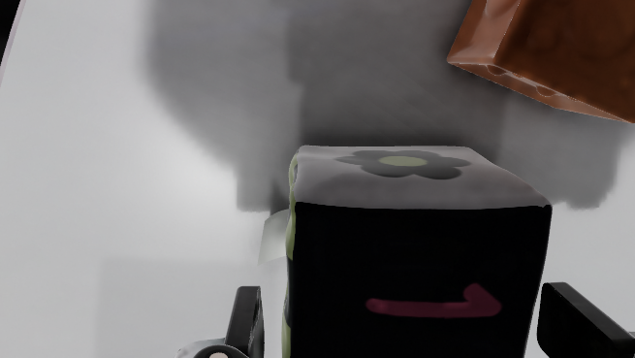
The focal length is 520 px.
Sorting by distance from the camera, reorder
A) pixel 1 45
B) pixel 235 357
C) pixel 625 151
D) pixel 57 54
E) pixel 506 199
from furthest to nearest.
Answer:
pixel 1 45, pixel 625 151, pixel 57 54, pixel 506 199, pixel 235 357

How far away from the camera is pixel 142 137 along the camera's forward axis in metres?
0.220

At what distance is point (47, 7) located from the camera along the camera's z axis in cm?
20.6

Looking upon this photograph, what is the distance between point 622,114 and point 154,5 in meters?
0.175

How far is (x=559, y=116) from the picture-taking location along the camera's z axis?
0.745 ft

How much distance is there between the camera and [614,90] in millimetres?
174

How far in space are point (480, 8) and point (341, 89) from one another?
63 mm

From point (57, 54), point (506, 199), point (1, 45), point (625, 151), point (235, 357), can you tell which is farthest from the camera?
point (1, 45)

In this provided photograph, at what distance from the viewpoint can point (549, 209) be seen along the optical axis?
5.96 inches

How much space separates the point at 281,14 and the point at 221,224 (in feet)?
0.306

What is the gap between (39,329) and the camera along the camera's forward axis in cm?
23.8

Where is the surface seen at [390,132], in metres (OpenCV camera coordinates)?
(0.031, -0.020, 0.225)

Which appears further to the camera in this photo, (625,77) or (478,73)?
(478,73)

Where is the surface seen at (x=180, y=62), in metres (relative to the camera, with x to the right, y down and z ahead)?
(-0.056, -0.048, 0.214)

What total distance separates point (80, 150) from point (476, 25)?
6.72 inches

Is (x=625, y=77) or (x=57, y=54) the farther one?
(x=57, y=54)

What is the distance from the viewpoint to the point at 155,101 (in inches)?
8.54

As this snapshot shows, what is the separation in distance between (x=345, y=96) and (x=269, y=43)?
3.8cm

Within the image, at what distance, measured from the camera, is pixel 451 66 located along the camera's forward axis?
220 millimetres

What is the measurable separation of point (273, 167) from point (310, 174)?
0.210ft

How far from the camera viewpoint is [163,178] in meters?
0.224

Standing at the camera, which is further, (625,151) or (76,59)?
(625,151)

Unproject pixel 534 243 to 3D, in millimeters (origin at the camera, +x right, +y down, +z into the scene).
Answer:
(63, 19, 152)
